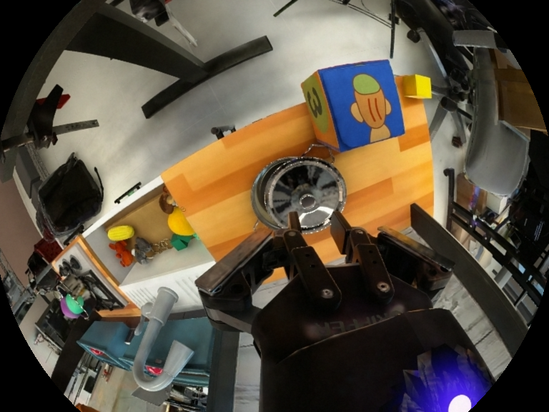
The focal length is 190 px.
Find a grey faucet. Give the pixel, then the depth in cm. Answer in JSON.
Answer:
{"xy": [164, 309], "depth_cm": 30.3}

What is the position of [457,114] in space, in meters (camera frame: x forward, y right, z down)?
(0.550, 0.860, -0.427)

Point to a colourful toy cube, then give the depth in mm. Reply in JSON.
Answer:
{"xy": [361, 101], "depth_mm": 136}

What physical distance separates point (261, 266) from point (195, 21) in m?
0.981

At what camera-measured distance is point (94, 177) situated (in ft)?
2.613

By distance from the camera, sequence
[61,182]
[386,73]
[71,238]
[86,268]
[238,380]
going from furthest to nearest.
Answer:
1. [61,182]
2. [71,238]
3. [86,268]
4. [238,380]
5. [386,73]

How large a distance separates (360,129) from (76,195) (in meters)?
1.256

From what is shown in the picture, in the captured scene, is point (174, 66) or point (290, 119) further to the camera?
point (174, 66)

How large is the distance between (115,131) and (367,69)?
1090 mm

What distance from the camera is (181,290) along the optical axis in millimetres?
343

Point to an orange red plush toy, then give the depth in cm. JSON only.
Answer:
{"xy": [127, 262], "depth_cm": 38.3}

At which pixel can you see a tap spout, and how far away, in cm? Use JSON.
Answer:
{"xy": [179, 356], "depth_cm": 19.7}

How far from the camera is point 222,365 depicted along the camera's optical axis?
18.0 cm

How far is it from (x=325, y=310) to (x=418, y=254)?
7.0 centimetres

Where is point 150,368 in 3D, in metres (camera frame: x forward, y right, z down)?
(0.229, -0.241, 0.314)

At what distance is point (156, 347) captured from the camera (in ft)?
0.831

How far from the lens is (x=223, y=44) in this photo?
0.585 meters

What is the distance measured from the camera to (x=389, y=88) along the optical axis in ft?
0.425

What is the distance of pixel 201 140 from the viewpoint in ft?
2.500

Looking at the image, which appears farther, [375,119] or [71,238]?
[71,238]

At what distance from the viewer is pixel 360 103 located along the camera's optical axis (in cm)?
13.7
